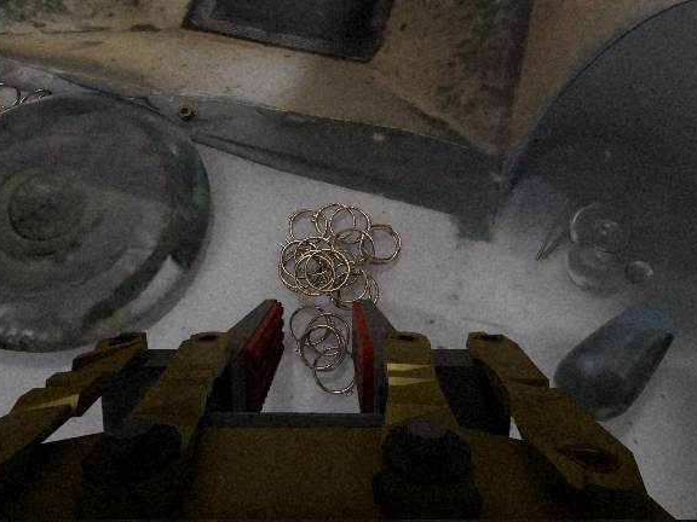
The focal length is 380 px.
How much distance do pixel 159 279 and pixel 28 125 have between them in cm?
10.5

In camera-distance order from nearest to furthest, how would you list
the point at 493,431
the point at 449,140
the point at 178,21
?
1. the point at 493,431
2. the point at 449,140
3. the point at 178,21

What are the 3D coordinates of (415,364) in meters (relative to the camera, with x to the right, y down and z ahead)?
(0.013, 0.020, 0.074)

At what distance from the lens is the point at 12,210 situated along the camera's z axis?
0.528 ft

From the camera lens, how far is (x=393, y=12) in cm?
27.8

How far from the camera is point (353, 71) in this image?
25.2 centimetres

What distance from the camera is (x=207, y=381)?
66 mm

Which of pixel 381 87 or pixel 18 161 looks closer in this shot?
pixel 18 161

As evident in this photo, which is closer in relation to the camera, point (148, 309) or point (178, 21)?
point (148, 309)

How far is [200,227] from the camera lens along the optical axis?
0.549 ft

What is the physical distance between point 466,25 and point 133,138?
213 mm

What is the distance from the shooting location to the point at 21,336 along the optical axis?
0.476 feet

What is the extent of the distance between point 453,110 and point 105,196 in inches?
7.43

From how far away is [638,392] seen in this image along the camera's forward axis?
0.14 m

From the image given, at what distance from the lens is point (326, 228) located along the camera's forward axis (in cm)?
17.6

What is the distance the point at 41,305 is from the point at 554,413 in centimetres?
18.0

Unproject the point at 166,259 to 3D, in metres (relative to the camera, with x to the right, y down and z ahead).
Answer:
(-0.078, -0.001, 0.157)
